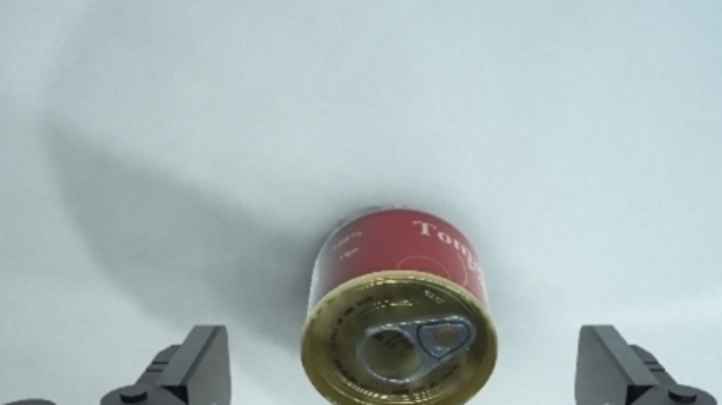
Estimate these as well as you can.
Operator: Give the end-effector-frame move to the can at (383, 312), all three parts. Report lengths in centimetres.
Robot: 0.5 cm left / 0.7 cm up / 0.9 cm forward
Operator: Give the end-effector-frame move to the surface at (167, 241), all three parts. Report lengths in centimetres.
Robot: 7.0 cm left / 1.8 cm up / 4.2 cm forward
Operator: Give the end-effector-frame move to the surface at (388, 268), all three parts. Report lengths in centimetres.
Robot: 0.4 cm left / 2.1 cm up / 0.6 cm forward
